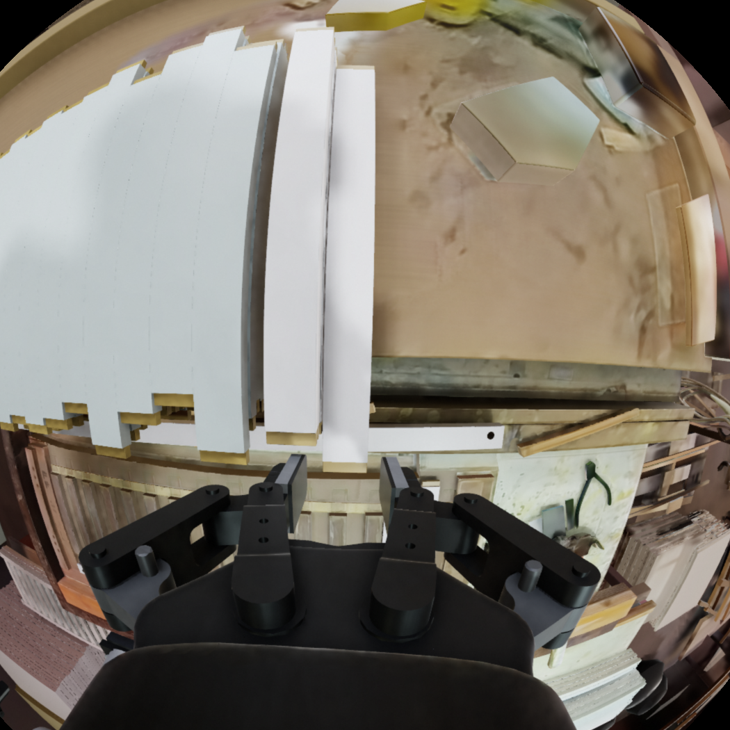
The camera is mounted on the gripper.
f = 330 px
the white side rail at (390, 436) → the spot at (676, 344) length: 29.8 cm
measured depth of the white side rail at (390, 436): 29.0 cm
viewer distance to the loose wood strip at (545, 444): 31.2 cm
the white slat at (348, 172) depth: 14.7 cm
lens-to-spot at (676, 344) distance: 21.1 cm
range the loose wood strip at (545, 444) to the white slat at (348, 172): 31.9 cm
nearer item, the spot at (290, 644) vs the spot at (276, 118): The spot at (290, 644)
